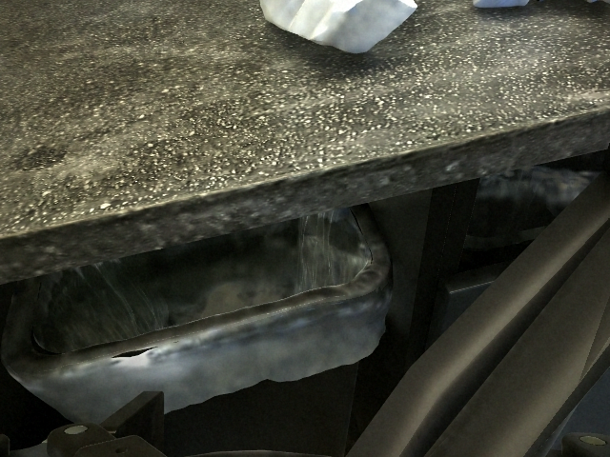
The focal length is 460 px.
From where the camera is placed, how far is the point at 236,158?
0.913 ft

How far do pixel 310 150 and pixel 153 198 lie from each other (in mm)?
96

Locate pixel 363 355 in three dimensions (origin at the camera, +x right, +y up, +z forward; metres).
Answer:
(0.068, -0.147, 0.526)

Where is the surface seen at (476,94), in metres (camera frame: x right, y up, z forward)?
(0.117, 0.092, 0.313)

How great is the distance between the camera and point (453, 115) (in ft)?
0.970

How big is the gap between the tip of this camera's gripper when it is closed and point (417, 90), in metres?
0.242

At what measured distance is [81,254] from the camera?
0.263 metres

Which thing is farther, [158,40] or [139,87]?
[158,40]

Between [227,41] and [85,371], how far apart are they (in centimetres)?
32.7

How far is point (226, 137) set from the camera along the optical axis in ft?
0.971

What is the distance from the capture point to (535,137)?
0.949ft

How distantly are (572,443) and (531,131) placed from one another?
230 mm

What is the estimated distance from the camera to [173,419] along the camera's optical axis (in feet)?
1.846

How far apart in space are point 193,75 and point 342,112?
13.5cm

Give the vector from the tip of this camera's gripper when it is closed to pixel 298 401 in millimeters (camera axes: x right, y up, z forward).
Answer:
(-4, -167, 449)

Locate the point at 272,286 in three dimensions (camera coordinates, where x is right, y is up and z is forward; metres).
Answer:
(-0.067, -0.117, 0.927)

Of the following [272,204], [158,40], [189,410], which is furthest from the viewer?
[189,410]

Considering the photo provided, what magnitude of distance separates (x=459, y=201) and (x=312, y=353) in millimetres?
233

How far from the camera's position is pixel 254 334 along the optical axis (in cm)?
43.9

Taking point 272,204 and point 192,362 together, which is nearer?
point 272,204

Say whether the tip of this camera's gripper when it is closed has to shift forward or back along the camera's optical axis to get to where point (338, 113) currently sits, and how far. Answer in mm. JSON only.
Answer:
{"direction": "forward", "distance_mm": 144}

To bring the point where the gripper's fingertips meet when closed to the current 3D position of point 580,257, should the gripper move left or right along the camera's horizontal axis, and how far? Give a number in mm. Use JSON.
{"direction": "right", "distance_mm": 23}

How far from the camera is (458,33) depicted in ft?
1.268

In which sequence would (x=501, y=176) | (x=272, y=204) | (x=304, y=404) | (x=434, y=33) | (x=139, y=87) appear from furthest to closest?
(x=501, y=176)
(x=304, y=404)
(x=434, y=33)
(x=139, y=87)
(x=272, y=204)

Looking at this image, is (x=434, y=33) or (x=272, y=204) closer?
(x=272, y=204)

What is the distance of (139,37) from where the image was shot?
0.431m

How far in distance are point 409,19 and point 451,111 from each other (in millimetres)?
164
